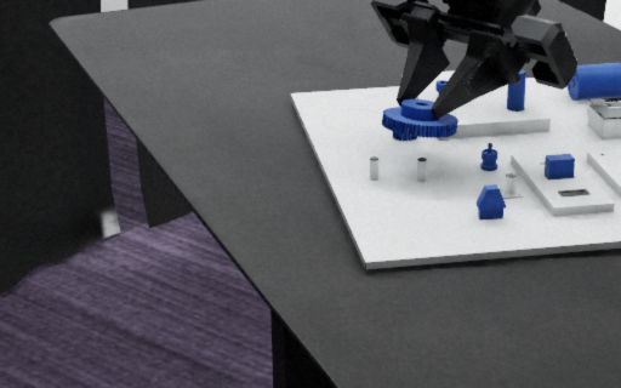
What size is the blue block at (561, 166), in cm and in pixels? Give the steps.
Physical size ≈ 2.4 cm
Opposite edges: (544, 166), (574, 166)
Size in the image = 574 − 544 = 30 px
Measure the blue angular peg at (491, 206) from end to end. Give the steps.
Physical size ≈ 2.8 cm
Opposite edges: (491, 185), (491, 219)
Size in the image = 219 − 185 = 34 px
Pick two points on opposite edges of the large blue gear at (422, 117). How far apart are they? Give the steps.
Physical size ≈ 6.2 cm
Opposite edges: (383, 112), (457, 123)
Size in the image = √((457 − 383)² + (123 − 112)²) = 75 px
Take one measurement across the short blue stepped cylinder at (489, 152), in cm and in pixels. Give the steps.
Physical size ≈ 2.4 cm
Opposite edges: (489, 143), (489, 170)
Size in the image = 170 − 143 = 27 px
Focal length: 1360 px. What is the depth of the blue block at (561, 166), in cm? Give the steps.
Distance from the camera = focal length × physical size ÷ size in the image = 1360 × 2.4 ÷ 30 = 108.8 cm
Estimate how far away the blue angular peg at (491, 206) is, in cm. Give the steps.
Distance from the camera = focal length × physical size ÷ size in the image = 1360 × 2.8 ÷ 34 = 112.0 cm
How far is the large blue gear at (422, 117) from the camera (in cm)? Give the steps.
Distance from the camera = focal length × physical size ÷ size in the image = 1360 × 6.2 ÷ 75 = 112.4 cm
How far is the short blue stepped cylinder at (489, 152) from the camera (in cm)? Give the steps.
Distance from the camera = focal length × physical size ÷ size in the image = 1360 × 2.4 ÷ 27 = 120.9 cm
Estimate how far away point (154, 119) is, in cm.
131.1
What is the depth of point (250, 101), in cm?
135.5
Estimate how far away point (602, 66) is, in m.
1.31
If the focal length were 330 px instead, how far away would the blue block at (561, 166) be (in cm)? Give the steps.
Distance from the camera = focal length × physical size ÷ size in the image = 330 × 2.4 ÷ 30 = 26.4 cm
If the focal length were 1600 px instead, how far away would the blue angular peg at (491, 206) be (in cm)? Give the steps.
Distance from the camera = focal length × physical size ÷ size in the image = 1600 × 2.8 ÷ 34 = 131.8 cm
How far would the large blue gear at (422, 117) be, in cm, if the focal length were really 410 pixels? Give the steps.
Distance from the camera = focal length × physical size ÷ size in the image = 410 × 6.2 ÷ 75 = 33.9 cm
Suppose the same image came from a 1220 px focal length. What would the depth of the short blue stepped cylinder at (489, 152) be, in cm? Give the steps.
Distance from the camera = focal length × physical size ÷ size in the image = 1220 × 2.4 ÷ 27 = 108.4 cm
